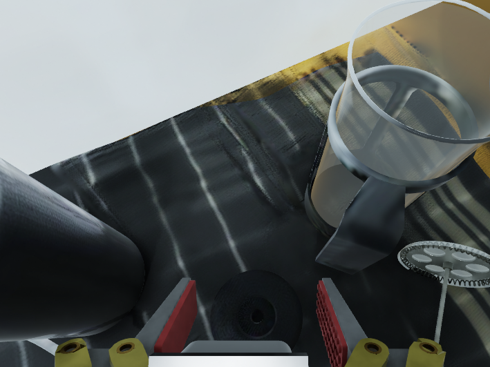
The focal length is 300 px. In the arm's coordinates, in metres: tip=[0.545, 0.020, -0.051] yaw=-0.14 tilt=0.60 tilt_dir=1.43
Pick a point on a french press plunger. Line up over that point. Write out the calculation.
French press plunger: at (421, 256)
Going straight down, the gripper lands at: (258, 297)
Error right in the image ~ 0.115 m
Error up in the image ~ 0.025 m
Image right, in the arm's axes = (cos(yaw), sin(yaw)) = (cos(-0.14), sin(-0.14)) = (0.990, -0.140)
Image up, in the arm's axes = (-sin(yaw), cos(yaw)) = (0.140, 0.990)
Move = error right * image right + error up * image up = 0.115 * (0.990, -0.140) + 0.025 * (0.140, 0.990) = (0.117, 0.009) m
New position = tip + move = (0.545, 0.020) + (0.117, 0.009) = (0.662, 0.029) m
Length of the move = sqrt(0.117**2 + 0.009**2) = 0.117 m
Lined up before moving (within 0.02 m)? 0.117 >= 0.02, so no
